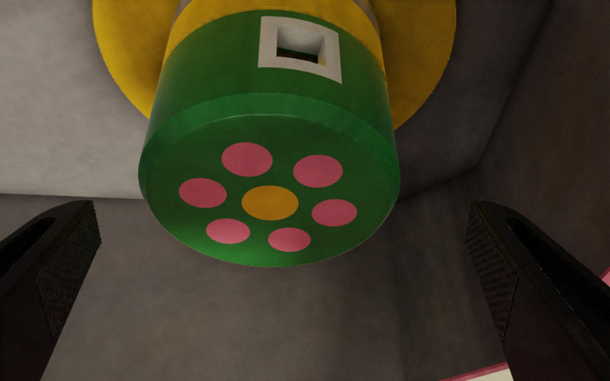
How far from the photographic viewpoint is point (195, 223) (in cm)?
11.6

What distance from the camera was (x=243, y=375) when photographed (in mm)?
157

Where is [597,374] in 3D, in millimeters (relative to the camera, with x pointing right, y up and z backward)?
(32, -20, -63)

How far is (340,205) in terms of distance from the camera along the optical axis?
0.365 feet

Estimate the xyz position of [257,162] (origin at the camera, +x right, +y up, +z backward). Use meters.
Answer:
(-0.009, 0.005, -0.101)

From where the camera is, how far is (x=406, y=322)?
0.17 metres

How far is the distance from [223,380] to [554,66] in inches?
4.57

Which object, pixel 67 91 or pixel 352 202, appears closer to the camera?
pixel 352 202

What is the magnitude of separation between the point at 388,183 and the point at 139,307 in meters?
0.10

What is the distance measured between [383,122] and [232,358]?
88 mm

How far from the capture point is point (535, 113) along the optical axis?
0.465 feet

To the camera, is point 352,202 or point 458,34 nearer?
point 352,202

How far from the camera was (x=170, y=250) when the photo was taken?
0.18 metres

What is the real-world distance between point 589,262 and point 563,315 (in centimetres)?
4.9

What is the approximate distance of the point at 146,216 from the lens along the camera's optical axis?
0.19 m

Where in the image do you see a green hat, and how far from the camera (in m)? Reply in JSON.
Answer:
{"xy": [224, 154], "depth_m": 0.100}

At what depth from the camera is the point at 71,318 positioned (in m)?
0.16

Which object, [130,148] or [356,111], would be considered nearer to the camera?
[356,111]
